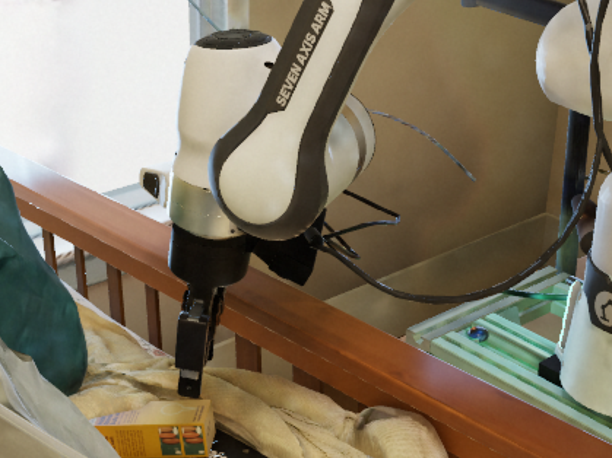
depth of the yellow box @ x=176, y=425 - 1.20 m
line length the yellow box @ x=176, y=425 to the point at x=450, y=270 - 1.92 m
the point at x=450, y=270 distance from viewpoint - 3.05 m
d(the point at x=533, y=435, the point at x=279, y=328) - 0.32 m
3D distance between the point at x=408, y=45 and the point at x=495, y=426 - 1.67 m
closest to lens, the point at x=495, y=426 or the point at x=570, y=204 - The point at x=495, y=426
